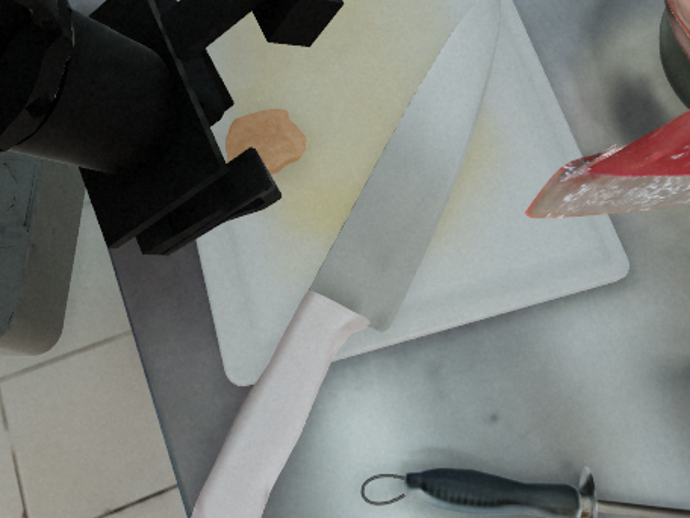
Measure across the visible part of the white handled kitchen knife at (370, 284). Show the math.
Actual size ~ 5.0 cm
Edge pixels: (325, 259), (402, 302)
Size in the image = sqrt((402 - 325)**2 + (302 - 259)**2) = 88 px
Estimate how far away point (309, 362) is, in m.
0.313
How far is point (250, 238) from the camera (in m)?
0.350
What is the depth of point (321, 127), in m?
0.374
